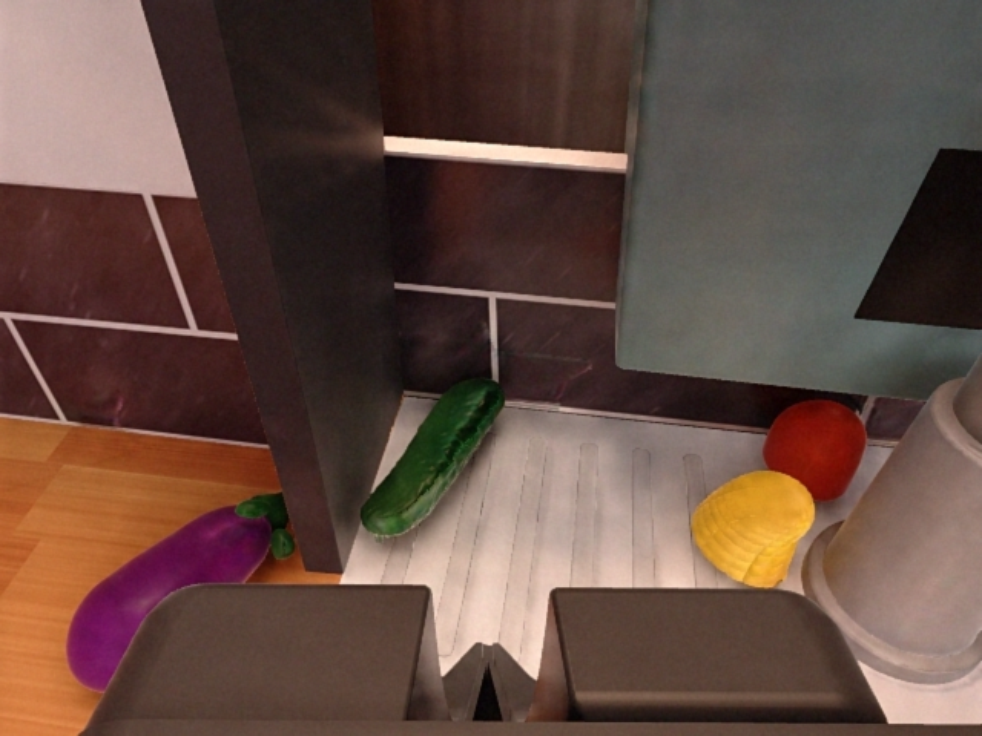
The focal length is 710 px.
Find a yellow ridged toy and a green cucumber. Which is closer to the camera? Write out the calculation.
Yellow ridged toy: at (777, 503), depth ≈ 19.7 cm
Green cucumber: at (453, 414), depth ≈ 23.7 cm
Depths: 19.7 < 23.7
Closer to the camera: yellow ridged toy
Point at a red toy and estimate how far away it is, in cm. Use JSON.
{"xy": [815, 450], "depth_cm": 21.9}
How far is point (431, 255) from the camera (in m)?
0.228
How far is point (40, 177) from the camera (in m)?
0.189
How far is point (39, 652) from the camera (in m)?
0.194
